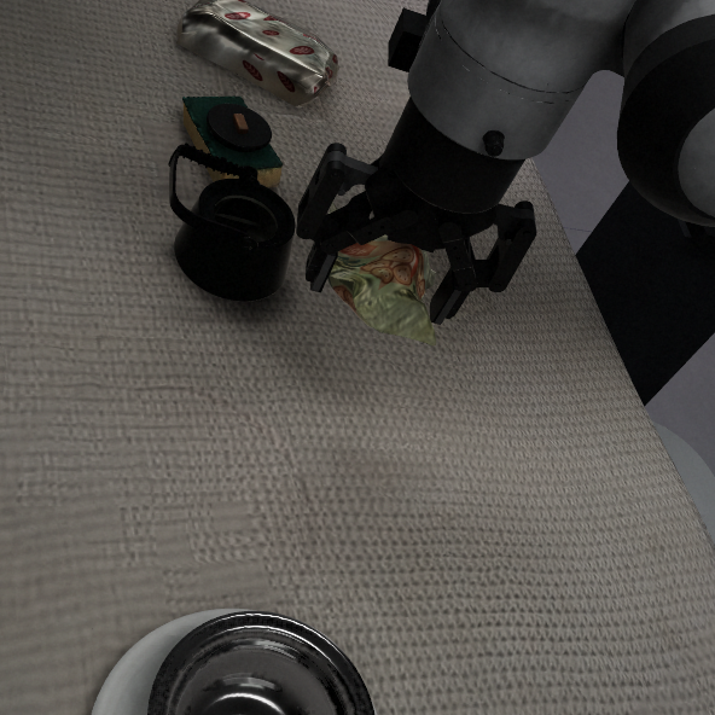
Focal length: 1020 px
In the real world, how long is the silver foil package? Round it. 16 centimeters.
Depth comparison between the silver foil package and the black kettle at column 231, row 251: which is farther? The silver foil package.
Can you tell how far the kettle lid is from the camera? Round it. 89 centimeters.
